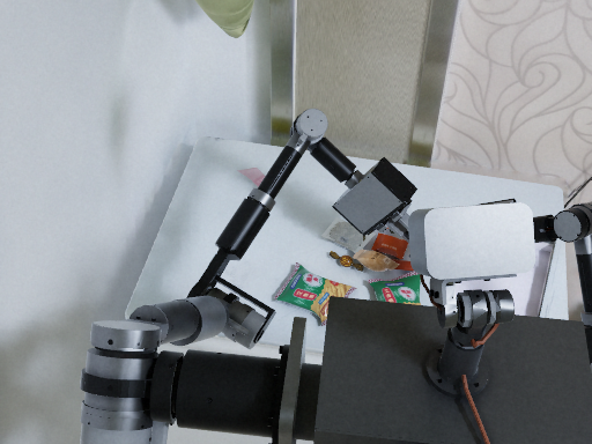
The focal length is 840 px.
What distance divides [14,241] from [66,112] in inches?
9.40

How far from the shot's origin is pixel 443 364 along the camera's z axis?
908mm

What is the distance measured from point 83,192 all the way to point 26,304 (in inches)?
9.69

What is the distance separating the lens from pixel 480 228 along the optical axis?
81.2 centimetres

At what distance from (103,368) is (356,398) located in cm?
30.0

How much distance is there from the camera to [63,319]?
5.119 feet

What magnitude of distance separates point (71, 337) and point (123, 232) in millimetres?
267

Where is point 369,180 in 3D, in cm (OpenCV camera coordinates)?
(12.8, -7.2, 147.2)

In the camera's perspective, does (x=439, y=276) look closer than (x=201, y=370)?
Yes

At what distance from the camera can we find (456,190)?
1837 mm

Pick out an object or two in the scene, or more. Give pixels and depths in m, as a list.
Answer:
- green cracker bag (309, 289): 1.584 m
- orange snack packet (386, 242): 1.698 m
- tan cake packet (376, 260): 1.623 m

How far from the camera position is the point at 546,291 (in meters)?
1.644

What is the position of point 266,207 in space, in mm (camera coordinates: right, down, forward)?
(-51, -25, 1466)

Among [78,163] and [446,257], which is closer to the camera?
[446,257]

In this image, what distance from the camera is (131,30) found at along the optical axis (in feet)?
5.297

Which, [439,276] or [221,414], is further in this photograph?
[221,414]

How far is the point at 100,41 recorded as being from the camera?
148.6 cm

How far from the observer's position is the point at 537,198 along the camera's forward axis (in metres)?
1.825
